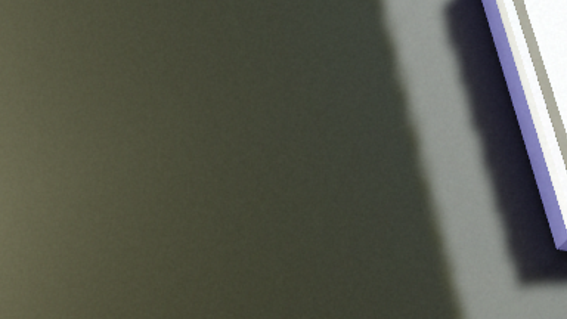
How much distance lies between the point at 155,61 and the tablet @ 561,56, point to point?
(A) 256 millimeters (B) 124 millimeters (C) 527 millimeters
(A) 256 millimeters
How far is the tablet @ 561,56 from where the picture was taken?
(A) 207 millimeters (B) 970 millimeters (C) 347 millimeters (D) 580 millimeters
(B) 970 millimeters
The point at 557,104 closer than 400 millimeters to the lens?
(A) No (B) Yes
(A) No
The point at 396,43 is how far from the camera?
(A) 984 millimeters (B) 491 millimeters
(A) 984 millimeters
Tell me the distance from the camera to the point at 155,61.
(A) 1709 millimeters (B) 876 millimeters (C) 3334 millimeters
(B) 876 millimeters
What's the distance to the point at 396,182 from the camera position?
(A) 910 millimeters (B) 485 millimeters
(A) 910 millimeters
Is the separation between the point at 330,278 and the camera under 410 millimeters?
(A) No (B) Yes
(A) No
